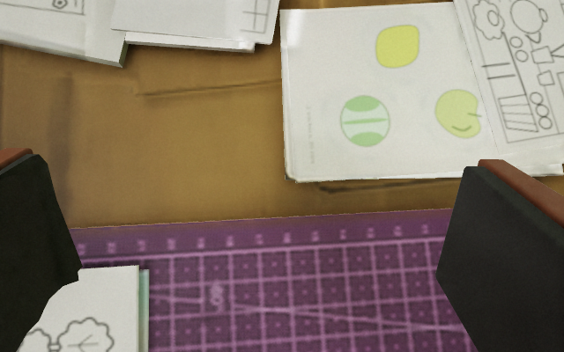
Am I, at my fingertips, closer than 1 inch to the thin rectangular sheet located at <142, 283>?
No
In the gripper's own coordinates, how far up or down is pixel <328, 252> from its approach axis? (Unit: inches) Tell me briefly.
Should be 1.7 inches down.
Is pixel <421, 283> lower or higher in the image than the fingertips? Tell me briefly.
In the image, pixel <421, 283> appears lower than the fingertips.
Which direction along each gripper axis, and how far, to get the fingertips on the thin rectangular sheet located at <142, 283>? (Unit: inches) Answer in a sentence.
Move the gripper 1.7 inches left, 1.9 inches down and 1.4 inches forward.
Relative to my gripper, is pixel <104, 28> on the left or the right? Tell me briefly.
Left, no doubt.
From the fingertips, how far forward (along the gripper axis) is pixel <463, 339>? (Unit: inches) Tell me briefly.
Around 1.2 inches to go.
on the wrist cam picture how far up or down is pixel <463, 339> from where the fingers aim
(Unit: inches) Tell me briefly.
I'd say 2.7 inches down.
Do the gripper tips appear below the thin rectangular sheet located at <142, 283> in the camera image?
No.
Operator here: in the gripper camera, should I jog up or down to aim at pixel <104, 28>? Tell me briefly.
Up, in the camera frame.
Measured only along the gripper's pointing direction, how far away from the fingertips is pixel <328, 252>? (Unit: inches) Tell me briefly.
Close to 1.8 inches.
